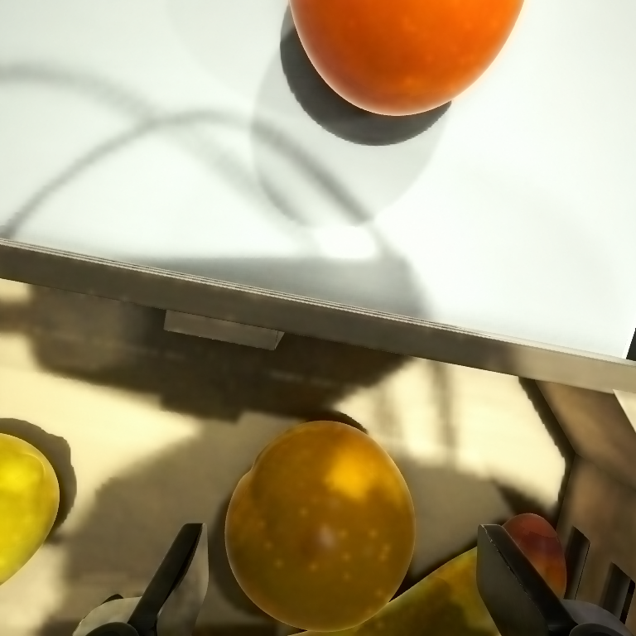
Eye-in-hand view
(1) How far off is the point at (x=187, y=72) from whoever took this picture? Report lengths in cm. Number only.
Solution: 15.0
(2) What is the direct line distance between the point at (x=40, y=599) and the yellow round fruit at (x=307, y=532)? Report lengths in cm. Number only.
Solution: 13.9
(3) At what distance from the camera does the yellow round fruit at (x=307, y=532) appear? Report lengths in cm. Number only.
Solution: 10.4
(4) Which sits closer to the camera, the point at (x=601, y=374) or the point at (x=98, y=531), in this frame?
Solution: point at (x=601, y=374)
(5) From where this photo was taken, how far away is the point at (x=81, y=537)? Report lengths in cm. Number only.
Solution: 16.0
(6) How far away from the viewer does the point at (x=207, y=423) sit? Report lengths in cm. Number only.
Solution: 15.6
